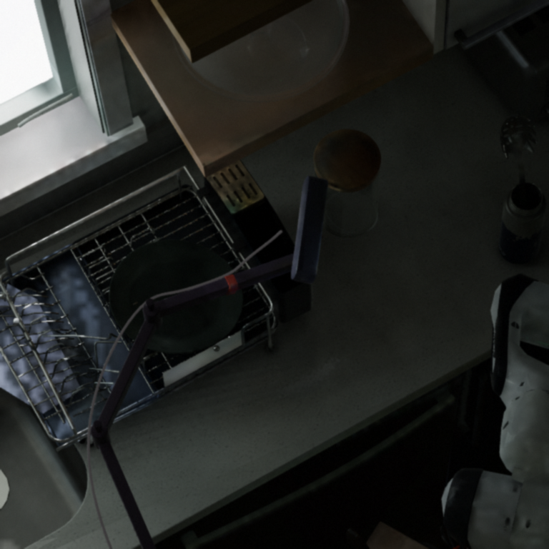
What is the depth value of the surface at (173, 368)?
Depth: 3.71m.
Depth of the surface at (460, 462) from the viewer?
About 4.38m.
What is the distance between the camera and the surface at (452, 304)?
3.90m.
Tell me the distance between the camera and the surface at (119, 83).
Maybe 3.75m.
What's the depth of the surface at (13, 442) in this frame?
It's 4.05m away.
Compute the depth of the surface at (469, 56) in camera coordinates.
The camera is 4.11m from the surface at (469, 56).
Determine the distance from the surface at (469, 56) to the surface at (173, 368).
Somewhere around 0.87m.
I'd like the distance from the camera to the surface at (453, 411).
Roughly 4.05m.
